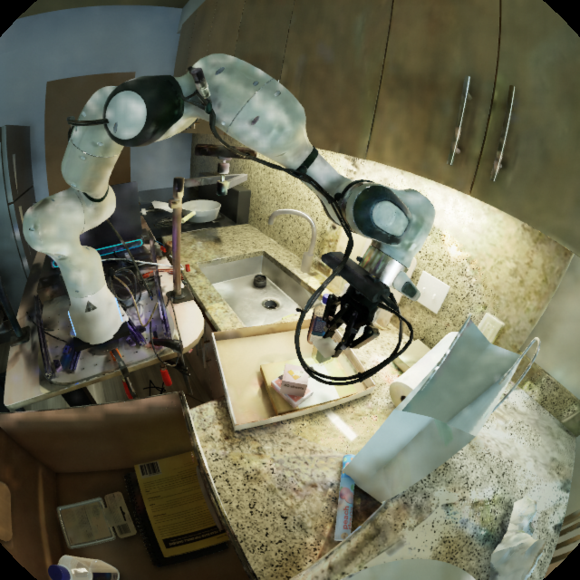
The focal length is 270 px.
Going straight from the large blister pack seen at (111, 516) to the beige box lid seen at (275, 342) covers 68 centimeters.
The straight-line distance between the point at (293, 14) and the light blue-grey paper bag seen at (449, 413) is 127 centimeters.
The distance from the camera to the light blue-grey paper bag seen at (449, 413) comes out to 46 centimeters.
